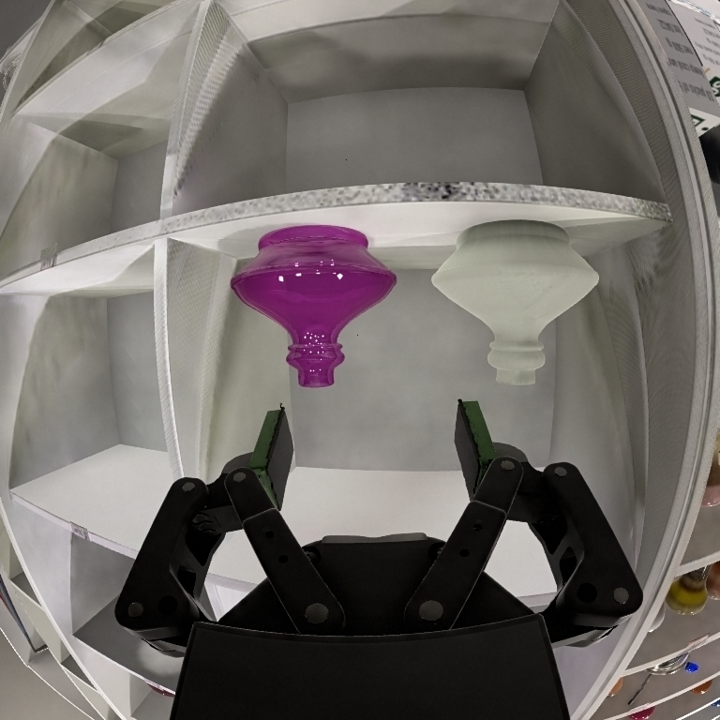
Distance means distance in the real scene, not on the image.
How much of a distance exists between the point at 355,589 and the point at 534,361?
9.38 inches

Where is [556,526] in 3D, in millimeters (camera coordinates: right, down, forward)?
(71, 60, 105)

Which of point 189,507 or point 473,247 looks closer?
point 189,507

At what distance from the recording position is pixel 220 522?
0.360 feet

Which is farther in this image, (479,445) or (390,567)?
(479,445)

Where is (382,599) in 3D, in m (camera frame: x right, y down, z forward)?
(0.006, 0.059, 0.074)

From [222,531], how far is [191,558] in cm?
1.9

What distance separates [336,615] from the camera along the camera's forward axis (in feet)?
0.21

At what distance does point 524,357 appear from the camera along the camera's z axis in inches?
10.28

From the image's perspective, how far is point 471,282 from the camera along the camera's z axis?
241mm

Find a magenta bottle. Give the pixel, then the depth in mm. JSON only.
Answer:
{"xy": [335, 291], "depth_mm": 251}

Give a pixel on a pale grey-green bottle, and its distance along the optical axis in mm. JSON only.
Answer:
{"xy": [508, 269], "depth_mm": 216}

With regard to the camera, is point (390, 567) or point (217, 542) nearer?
point (390, 567)

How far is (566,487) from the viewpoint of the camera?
3.71 inches

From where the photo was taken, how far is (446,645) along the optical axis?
0.03 meters

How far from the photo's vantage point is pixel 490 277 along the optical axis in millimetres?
227

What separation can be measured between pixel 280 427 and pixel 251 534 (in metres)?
0.06

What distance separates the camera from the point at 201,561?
0.10 metres

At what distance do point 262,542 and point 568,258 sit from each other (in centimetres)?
24.7
